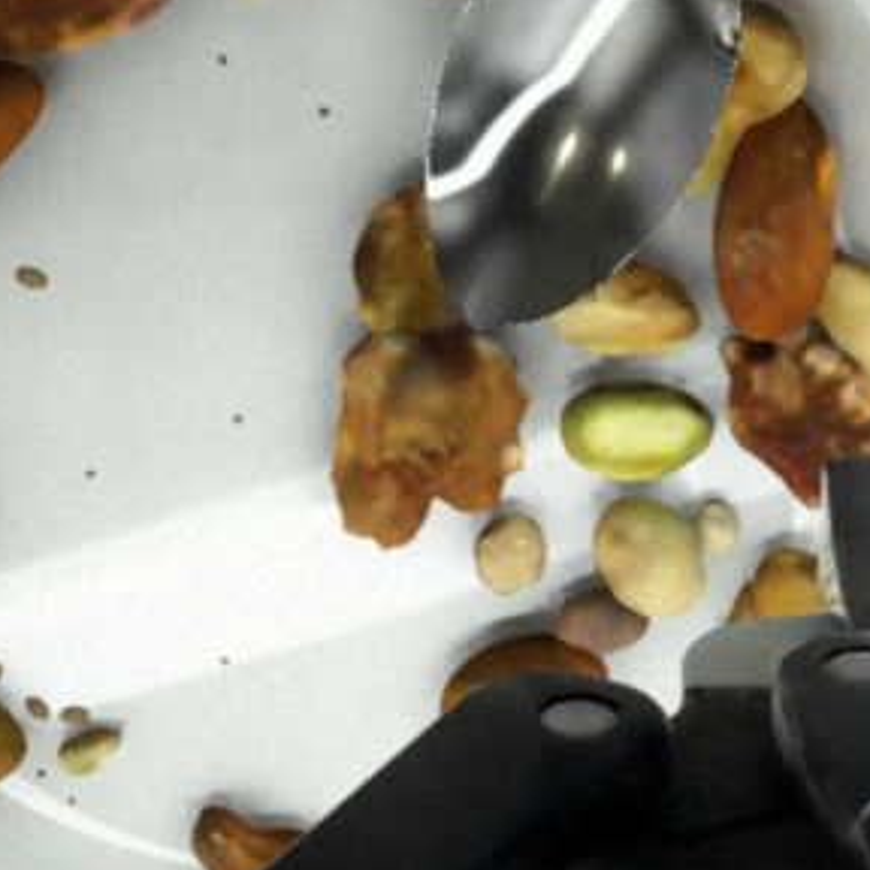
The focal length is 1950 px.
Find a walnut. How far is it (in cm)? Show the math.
Position in the image: (400, 442)
Endpoints: (335, 451), (528, 408)
Span in the image = sqrt((528 - 335)**2 + (451 - 408)**2) = 198 px
Real span ~ 2.1 cm
Depth = focal length * real span / span in the image = 1950 * 2.1 / 198 = 20.7 cm
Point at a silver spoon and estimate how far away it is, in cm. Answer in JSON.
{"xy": [608, 61], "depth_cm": 19.7}
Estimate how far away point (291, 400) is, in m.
0.22
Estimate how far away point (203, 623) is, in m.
0.23
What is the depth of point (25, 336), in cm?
21.3
